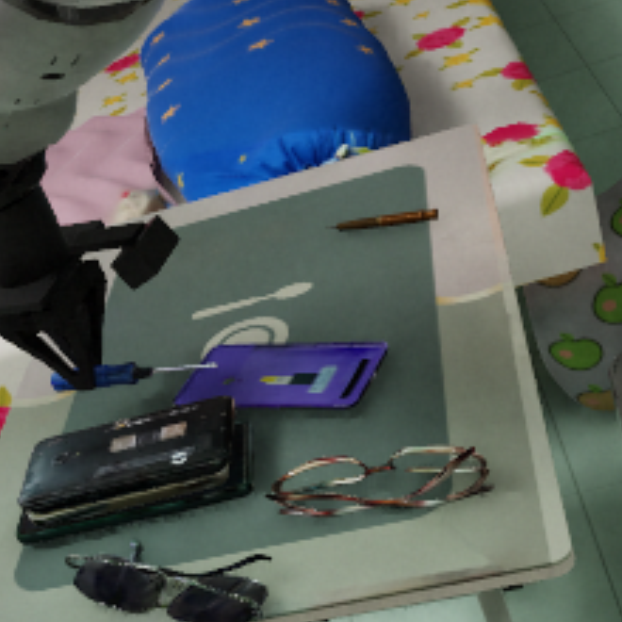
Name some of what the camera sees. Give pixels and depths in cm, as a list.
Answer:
- black phone (241,484): 74.4 cm
- red framed eyeglasses (326,476): 72.1 cm
- purple phone back cover (255,383): 85.3 cm
- black disassembled smartphone (210,442): 74.6 cm
- dark sunglasses (128,586): 70.0 cm

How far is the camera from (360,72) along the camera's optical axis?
140.4 centimetres

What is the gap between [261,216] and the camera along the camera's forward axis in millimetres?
1094

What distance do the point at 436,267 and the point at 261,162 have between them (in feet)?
1.353

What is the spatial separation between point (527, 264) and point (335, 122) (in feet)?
0.890

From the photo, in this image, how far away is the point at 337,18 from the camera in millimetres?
1590

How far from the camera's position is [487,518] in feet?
2.183

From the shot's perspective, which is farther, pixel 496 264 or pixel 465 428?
pixel 496 264

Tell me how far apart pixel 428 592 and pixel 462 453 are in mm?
83

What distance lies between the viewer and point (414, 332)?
851 millimetres

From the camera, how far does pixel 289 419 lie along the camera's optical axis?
805 millimetres

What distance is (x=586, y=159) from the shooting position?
2211mm

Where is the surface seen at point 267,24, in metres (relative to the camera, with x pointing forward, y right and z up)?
(1.584, -0.059, 0.368)

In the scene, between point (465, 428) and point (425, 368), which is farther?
point (425, 368)

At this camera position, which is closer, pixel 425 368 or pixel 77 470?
pixel 77 470

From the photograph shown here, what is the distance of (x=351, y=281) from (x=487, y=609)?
1.017 feet

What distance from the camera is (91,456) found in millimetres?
767

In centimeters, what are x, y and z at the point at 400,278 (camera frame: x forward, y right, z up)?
(92.1, 6.7, 2.4)
